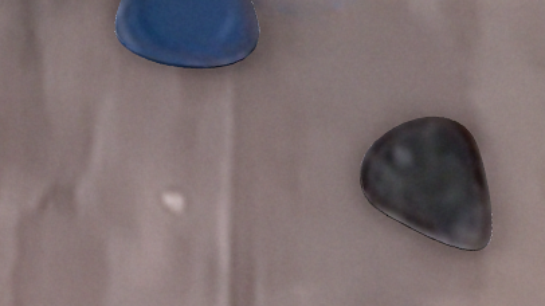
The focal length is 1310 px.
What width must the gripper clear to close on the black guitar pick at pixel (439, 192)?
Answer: 2.6 centimeters, roughly.
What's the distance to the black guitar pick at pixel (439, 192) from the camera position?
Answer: The depth is 26.4 centimeters.
